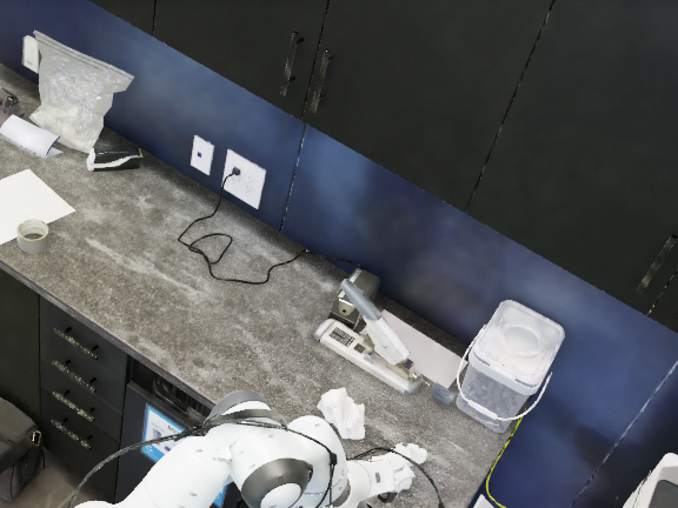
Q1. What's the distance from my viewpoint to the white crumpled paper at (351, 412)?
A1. 2.2m

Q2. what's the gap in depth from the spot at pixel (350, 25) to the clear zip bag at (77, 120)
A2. 0.9m

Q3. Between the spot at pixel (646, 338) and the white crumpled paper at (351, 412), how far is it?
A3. 0.8m

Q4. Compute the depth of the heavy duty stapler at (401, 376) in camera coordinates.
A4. 2.4m

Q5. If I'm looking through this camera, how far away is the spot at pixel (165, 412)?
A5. 2.4m

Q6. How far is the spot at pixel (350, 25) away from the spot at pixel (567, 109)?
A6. 0.5m

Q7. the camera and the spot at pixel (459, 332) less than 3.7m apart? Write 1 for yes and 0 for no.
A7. 1

